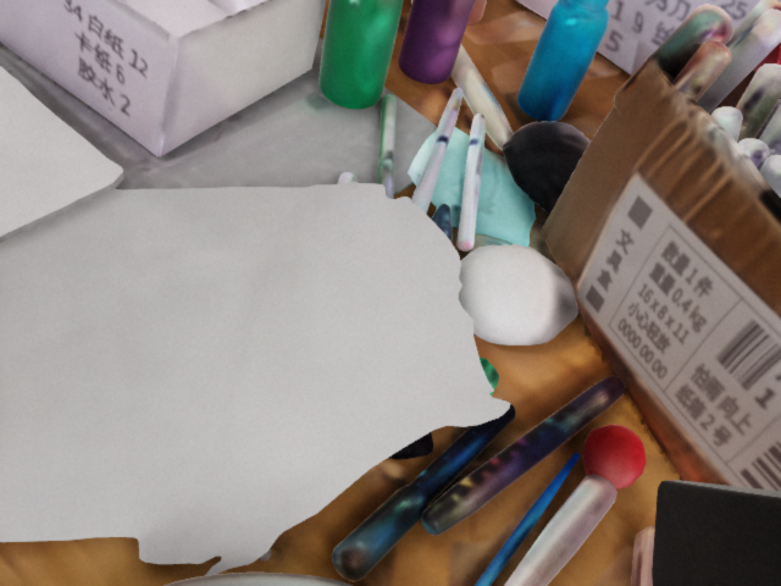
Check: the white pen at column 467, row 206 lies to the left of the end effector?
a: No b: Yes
a: No

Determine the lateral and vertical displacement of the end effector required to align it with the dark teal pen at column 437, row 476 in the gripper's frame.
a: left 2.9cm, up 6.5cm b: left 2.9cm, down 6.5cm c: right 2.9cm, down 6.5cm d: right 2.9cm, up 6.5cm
c: right 2.9cm, down 6.5cm

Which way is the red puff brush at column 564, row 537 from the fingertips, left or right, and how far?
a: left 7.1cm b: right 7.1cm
b: right 7.1cm

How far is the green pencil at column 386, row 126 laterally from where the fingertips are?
right 0.9cm

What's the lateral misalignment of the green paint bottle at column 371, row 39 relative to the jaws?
right 0.2cm

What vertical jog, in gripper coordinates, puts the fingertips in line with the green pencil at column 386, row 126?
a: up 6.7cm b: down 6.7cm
a: up 6.7cm

